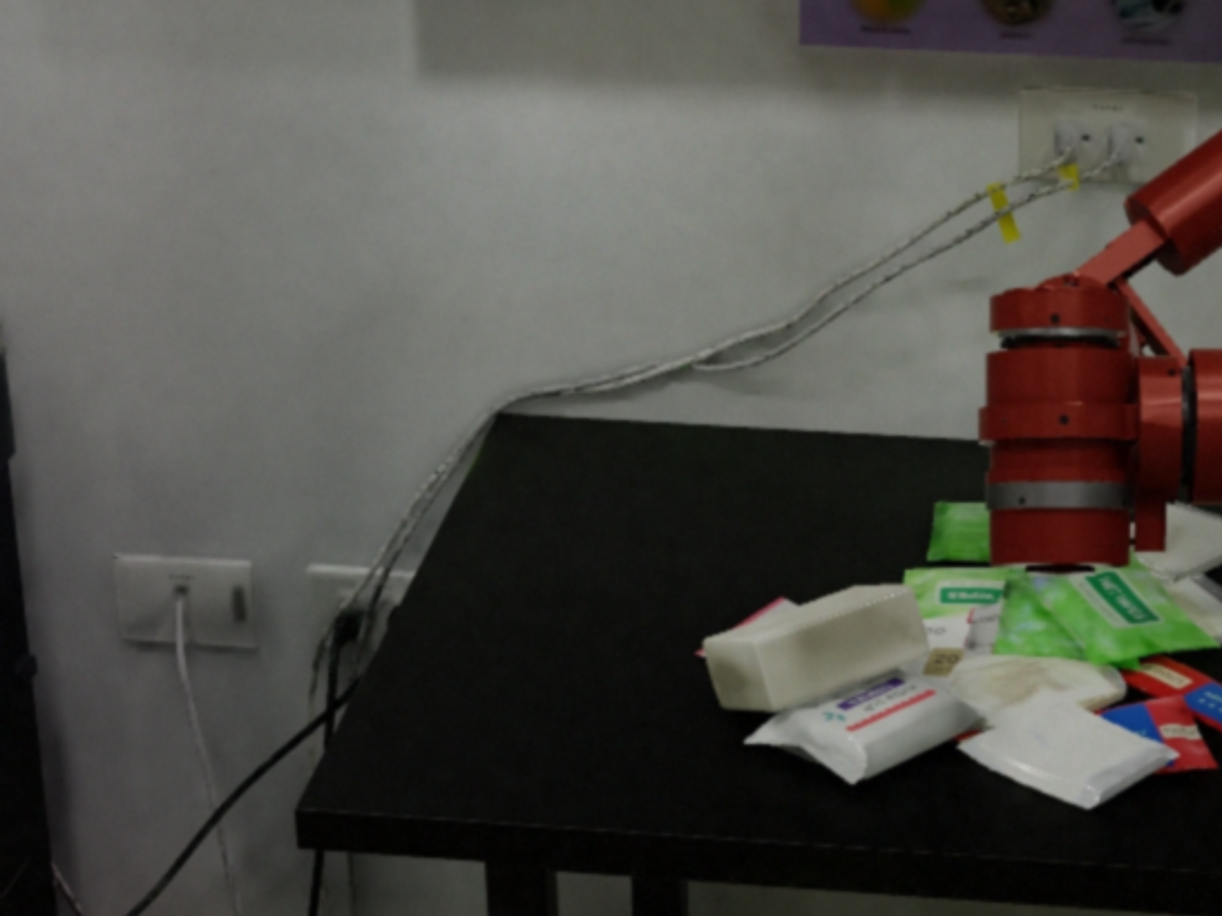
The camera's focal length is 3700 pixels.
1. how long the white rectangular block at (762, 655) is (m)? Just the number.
0.15
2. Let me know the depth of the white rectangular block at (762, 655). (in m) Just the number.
2.36
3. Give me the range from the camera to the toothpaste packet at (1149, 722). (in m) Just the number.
2.41
